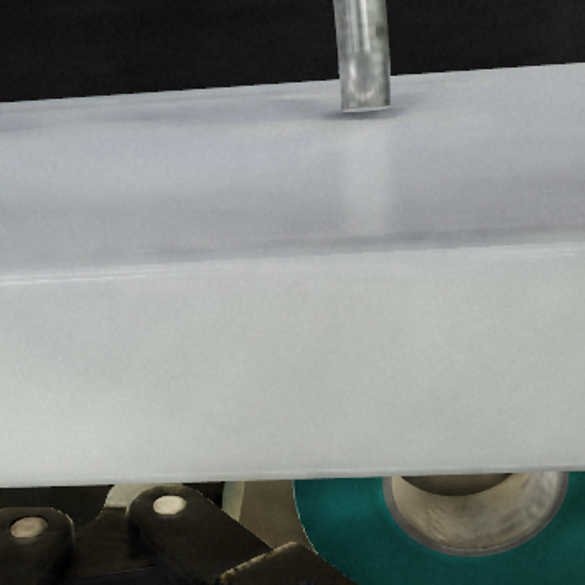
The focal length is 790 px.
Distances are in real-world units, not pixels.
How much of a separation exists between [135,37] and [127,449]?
33.07 inches

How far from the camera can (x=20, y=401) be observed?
0.060 metres

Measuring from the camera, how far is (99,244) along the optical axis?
6.0 cm

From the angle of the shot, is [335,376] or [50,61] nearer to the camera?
[335,376]

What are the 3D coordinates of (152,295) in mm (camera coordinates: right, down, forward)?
(-10, 0, 57)

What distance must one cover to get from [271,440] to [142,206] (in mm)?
25

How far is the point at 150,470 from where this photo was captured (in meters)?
0.062

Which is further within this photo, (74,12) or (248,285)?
(74,12)

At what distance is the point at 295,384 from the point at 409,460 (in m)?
0.011

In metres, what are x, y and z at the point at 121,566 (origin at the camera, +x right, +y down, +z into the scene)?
(-0.023, 0.037, 0.107)

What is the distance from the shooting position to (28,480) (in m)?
0.063

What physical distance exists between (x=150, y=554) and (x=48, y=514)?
0.016m

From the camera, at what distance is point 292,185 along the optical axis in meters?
0.076

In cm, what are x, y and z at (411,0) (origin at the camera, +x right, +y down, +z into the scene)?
(12.0, -29.6, 81.9)

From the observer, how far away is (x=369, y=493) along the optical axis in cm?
15.7

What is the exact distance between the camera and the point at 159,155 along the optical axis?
97mm

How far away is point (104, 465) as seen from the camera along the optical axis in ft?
0.203

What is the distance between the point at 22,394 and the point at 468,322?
0.034 meters

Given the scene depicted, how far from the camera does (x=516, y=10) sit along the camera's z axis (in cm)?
82.0

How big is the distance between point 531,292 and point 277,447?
0.86 inches
